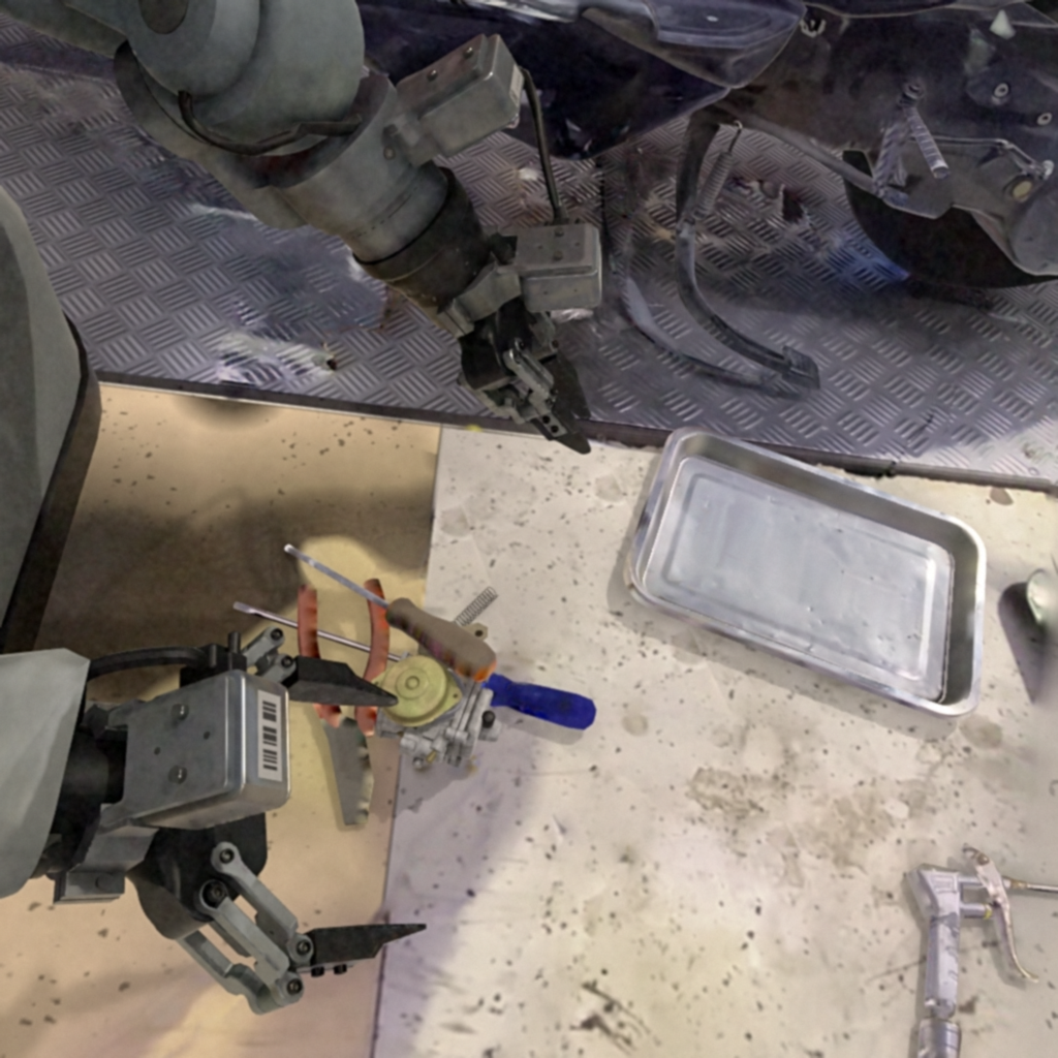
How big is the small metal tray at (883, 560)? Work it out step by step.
Actual size ~ 30.9 cm
Edge pixels: (643, 508), (982, 630)
Size in the image = sqrt((982 - 643)**2 + (630 - 508)**2) = 360 px
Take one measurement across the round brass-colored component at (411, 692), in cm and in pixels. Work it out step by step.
Actual size ~ 5.2 cm
Edge pixels: (382, 710), (449, 670)
Size in the image = sqrt((449 - 382)**2 + (710 - 670)**2) = 78 px
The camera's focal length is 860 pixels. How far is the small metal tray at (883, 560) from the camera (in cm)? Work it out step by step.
Distance = focal length * actual size / size in the image = 860 * 30.9 / 360 = 73.8 cm
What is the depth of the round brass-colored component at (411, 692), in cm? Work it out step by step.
Distance = focal length * actual size / size in the image = 860 * 5.2 / 78 = 57.3 cm
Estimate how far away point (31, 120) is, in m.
0.97
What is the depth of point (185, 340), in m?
0.83
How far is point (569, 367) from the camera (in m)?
0.57
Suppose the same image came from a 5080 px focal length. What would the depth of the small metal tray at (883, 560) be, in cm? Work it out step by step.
Distance = focal length * actual size / size in the image = 5080 * 30.9 / 360 = 436.0 cm
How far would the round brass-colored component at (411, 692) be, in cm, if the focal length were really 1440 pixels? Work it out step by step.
Distance = focal length * actual size / size in the image = 1440 * 5.2 / 78 = 96.0 cm
